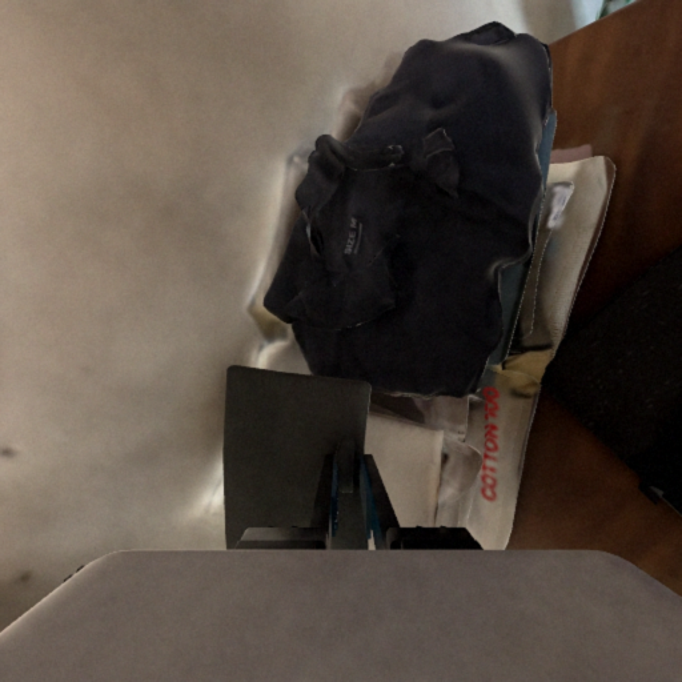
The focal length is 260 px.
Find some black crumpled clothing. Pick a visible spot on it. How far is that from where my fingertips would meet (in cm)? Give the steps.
Where the fingertips would meet: at (348, 469), depth ≈ 17.4 cm
Black crumpled clothing: at (424, 265), depth ≈ 20.7 cm
Forward = object depth - fingertip depth = 20.7 - 17.4 = 3.3 cm
Right of the fingertips ≈ 6.0 cm
Down from the fingertips ≈ -14.4 cm
Straight-line distance = √(forward² + right² + down²) = √(3.3² + 6.0² + (-14.4)²) = 15.9 cm
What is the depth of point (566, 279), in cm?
26.7
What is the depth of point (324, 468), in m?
0.153
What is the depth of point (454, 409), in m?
0.280
